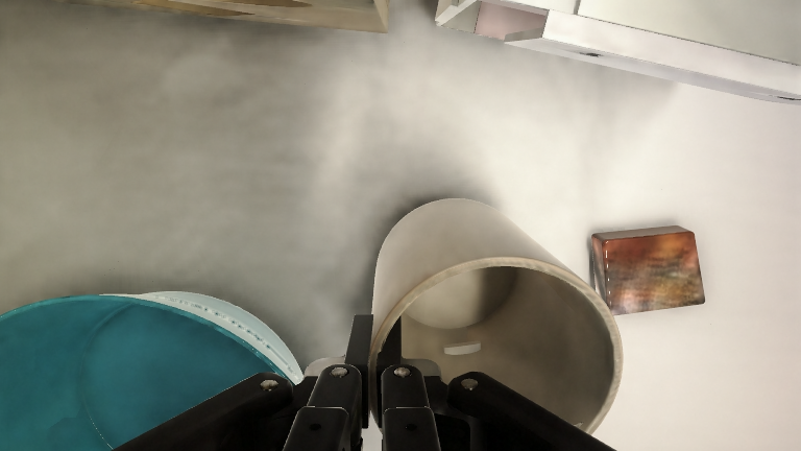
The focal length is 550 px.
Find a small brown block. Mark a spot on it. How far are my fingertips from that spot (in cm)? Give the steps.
Where the fingertips would meet: at (377, 340), depth ≈ 20.1 cm
Small brown block: at (672, 282), depth ≈ 26.5 cm
Ahead = object depth - fingertip depth = 26.5 - 20.1 = 6.4 cm
Right of the fingertips ≈ 13.8 cm
Down from the fingertips ≈ -1.5 cm
Distance = √(ahead² + right² + down²) = √(6.4² + 13.8² + (-1.5)²) = 15.3 cm
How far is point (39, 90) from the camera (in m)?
0.253
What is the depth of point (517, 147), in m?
0.260
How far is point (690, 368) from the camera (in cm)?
29.4
